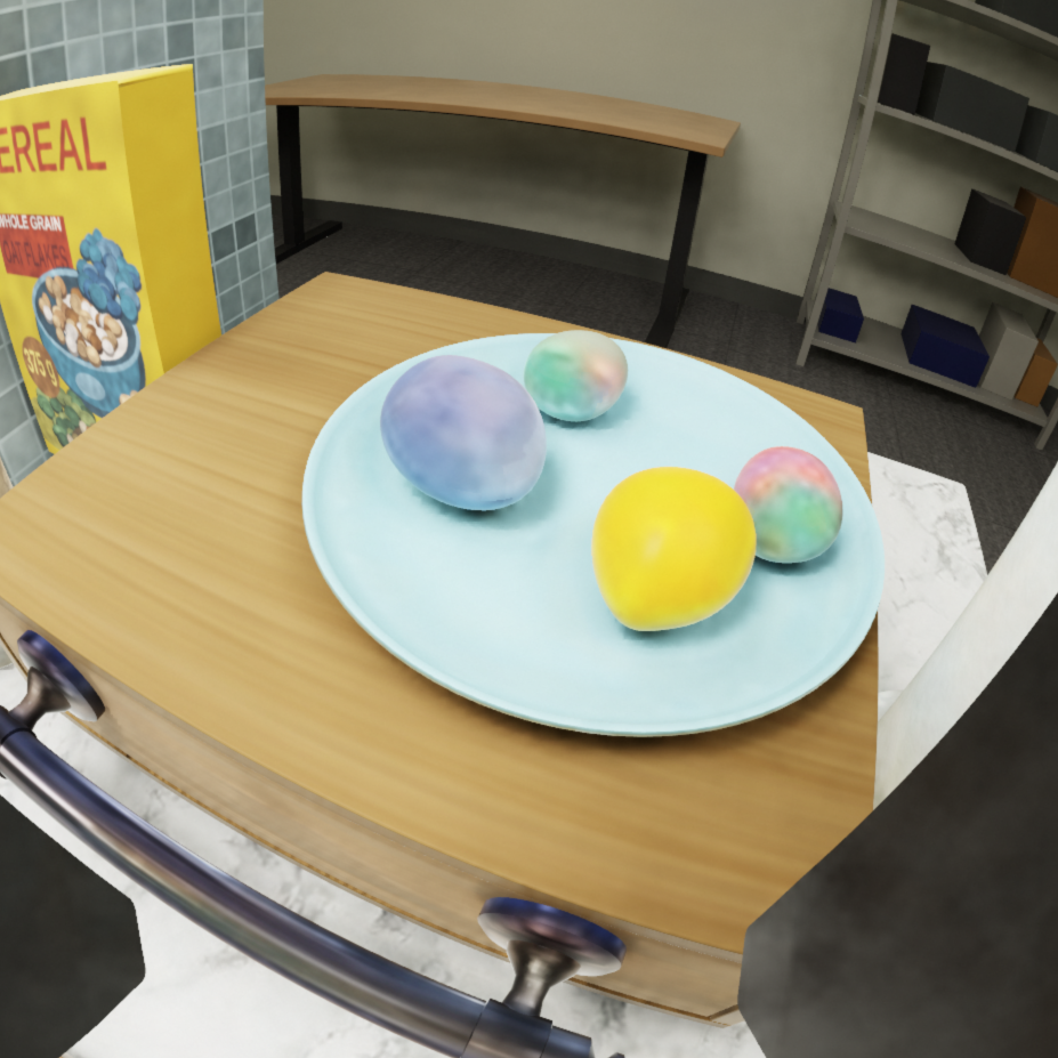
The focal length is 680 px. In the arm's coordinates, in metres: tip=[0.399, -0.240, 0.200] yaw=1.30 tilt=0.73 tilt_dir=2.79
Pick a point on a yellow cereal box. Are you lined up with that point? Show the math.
Yellow cereal box: pixel (56, 208)
Where the gripper would land if it went straight down: (445, 1049)
Gap right in the image ≈ -0.264 m
Gap up in the image ≈ 0.343 m
Image right, in the arm's axes = (cos(yaw), sin(yaw)) = (cos(1.30), sin(1.30)) = (0.267, 0.964)
Image up, in the arm's axes = (-sin(yaw), cos(yaw)) = (-0.964, 0.267)
Move = gap right × image right + gap up × image up = -0.264 × (0.267, 0.964) + 0.343 × (-0.964, 0.267) = (-0.401, -0.163) m
New position = tip + move = (0.399, -0.240) + (-0.401, -0.163) = (-0.002, -0.403) m
Distance to move = √((-0.401)² + (-0.163)²) = 0.433 m
Lined up (within 0.02 m)? 0.433 ≥ 0.02, so no
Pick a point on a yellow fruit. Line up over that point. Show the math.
Yellow fruit: pixel (672, 518)
Where the gripper would land if it went straight down: (445, 1049)
Gap right in the image ≈ 0.065 m
Gap up in the image ≈ 0.147 m
Image right, in the arm's axes = (cos(yaw), sin(yaw)) = (cos(1.30), sin(1.30)) = (0.267, 0.964)
Image up, in the arm's axes = (-sin(yaw), cos(yaw)) = (-0.964, 0.267)
Move = gap right × image right + gap up × image up = 0.065 × (0.267, 0.964) + 0.147 × (-0.964, 0.267) = (-0.124, 0.102) m
New position = tip + move = (0.399, -0.240) + (-0.124, 0.102) = (0.275, -0.138) m
Distance to move = √((-0.124)² + 0.102²) = 0.161 m
Lined up to begin with (within 0.02 m)? 0.161 ≥ 0.02, so no
